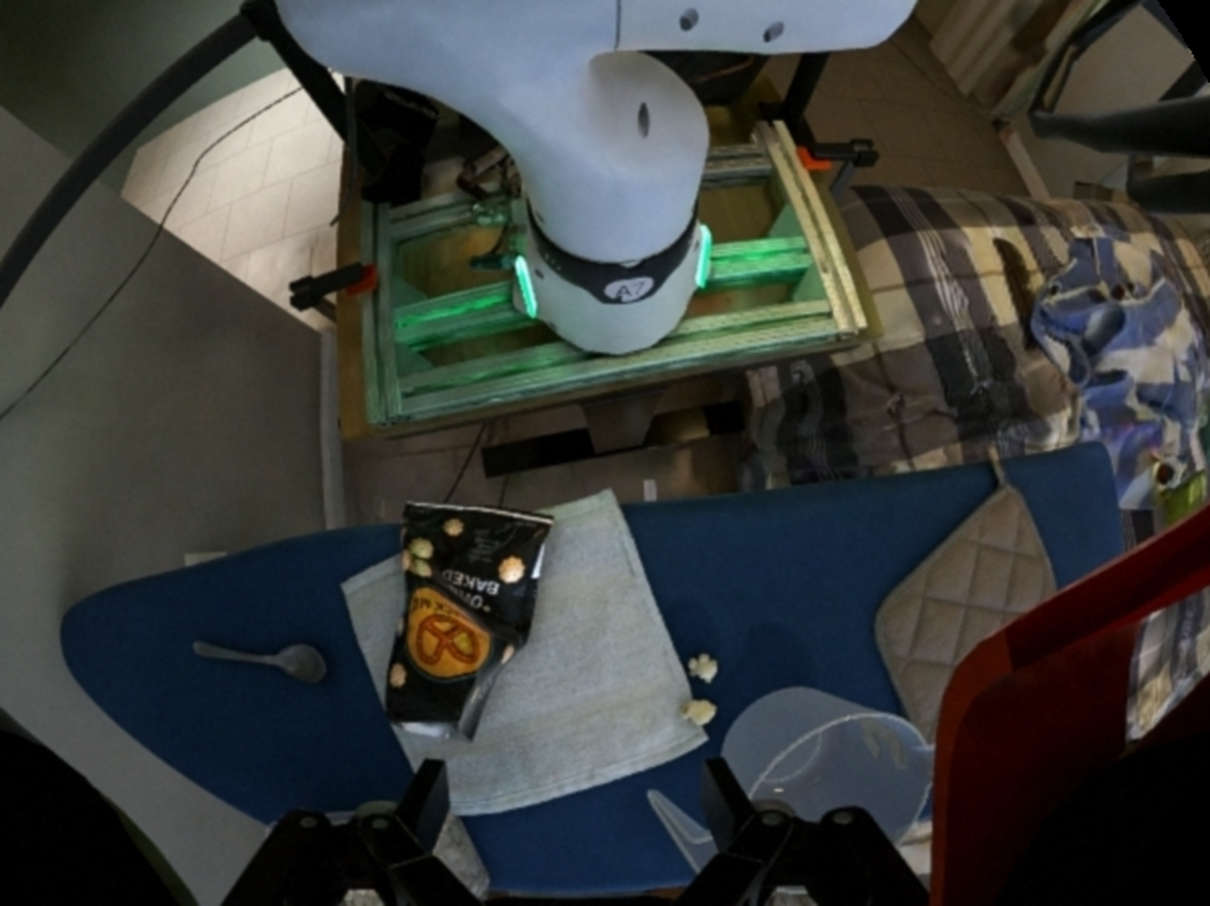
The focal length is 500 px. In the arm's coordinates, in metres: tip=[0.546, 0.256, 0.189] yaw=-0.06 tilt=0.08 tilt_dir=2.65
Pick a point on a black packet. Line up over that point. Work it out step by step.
Black packet: at (447, 687)
Where the gripper would land: (594, 637)
Error right in the image: about -0.080 m
Error up in the image: about -0.010 m
Image right, in the arm's axes = (cos(yaw), sin(yaw)) = (cos(-0.06), sin(-0.06)) = (0.998, -0.060)
Image up, in the arm's axes = (-sin(yaw), cos(yaw)) = (0.060, 0.998)
Move = error right * image right + error up * image up = -0.080 * (0.998, -0.060) + (-0.010) * (0.060, 0.998) = (-0.080, -0.005) m
Goal = tip + move = (0.546, 0.256) + (-0.080, -0.005) = (0.466, 0.251) m
Length of the move = sqrt((-0.080)^2 + (-0.005)^2) = 0.080 m
Lined up before moving (within 0.02 m)? 0.080 >= 0.02, so no
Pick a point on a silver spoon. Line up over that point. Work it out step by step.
Silver spoon: at (288, 659)
Where the gripper would land: (594, 637)
Error right in the image: about -0.264 m
Error up in the image: about -0.047 m
Image right, in the arm's axes = (cos(yaw), sin(yaw)) = (cos(-0.06), sin(-0.06)) = (0.998, -0.060)
Image up, in the arm's axes = (-sin(yaw), cos(yaw)) = (0.060, 0.998)
Move = error right * image right + error up * image up = -0.264 * (0.998, -0.060) + (-0.047) * (0.060, 0.998) = (-0.266, -0.031) m
Goal = tip + move = (0.546, 0.256) + (-0.266, -0.031) = (0.280, 0.225) m
Length of the move = sqrt((-0.266)^2 + (-0.031)^2) = 0.268 m
Lined up before moving (within 0.02 m)? 0.268 >= 0.02, so no
